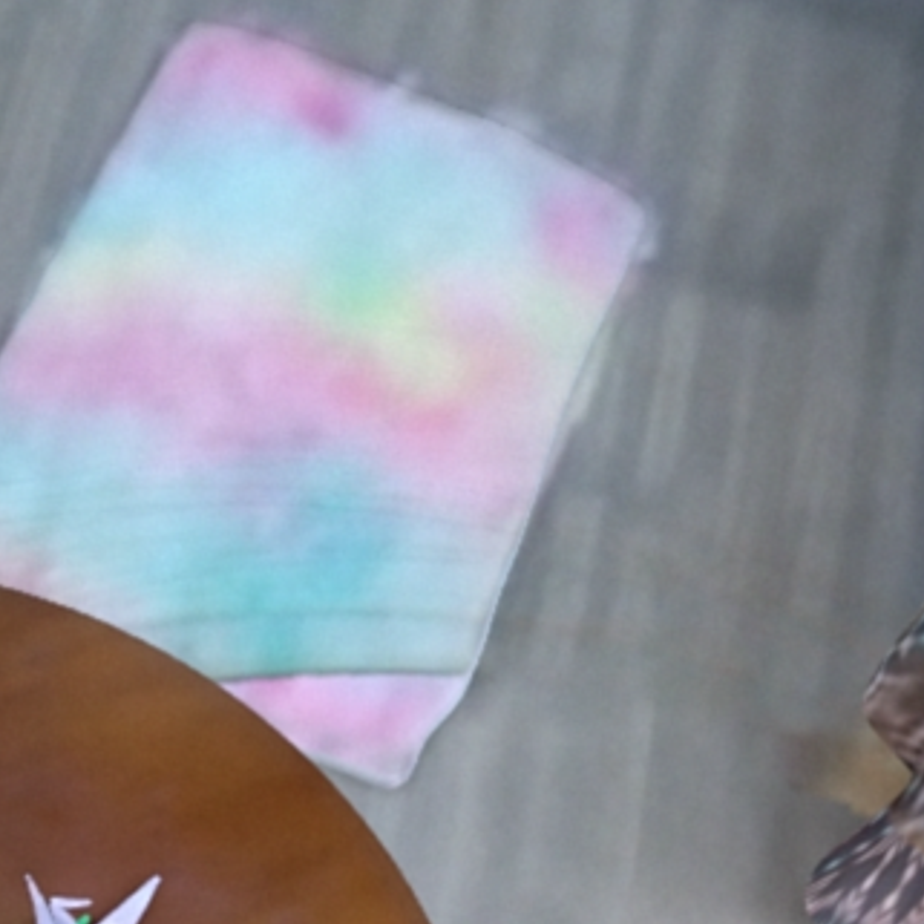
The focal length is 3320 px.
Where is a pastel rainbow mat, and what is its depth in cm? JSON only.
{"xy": [372, 453], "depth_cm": 244.0}
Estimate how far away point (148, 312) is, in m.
2.46
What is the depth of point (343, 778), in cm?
231.3
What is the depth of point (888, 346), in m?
2.62
